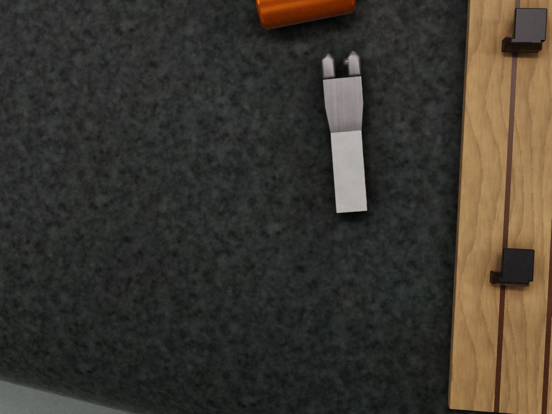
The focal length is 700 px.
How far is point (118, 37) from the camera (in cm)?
24.2
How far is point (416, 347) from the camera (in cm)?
23.3
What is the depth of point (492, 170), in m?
0.224
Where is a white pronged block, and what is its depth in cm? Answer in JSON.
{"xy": [342, 103], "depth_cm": 22.7}
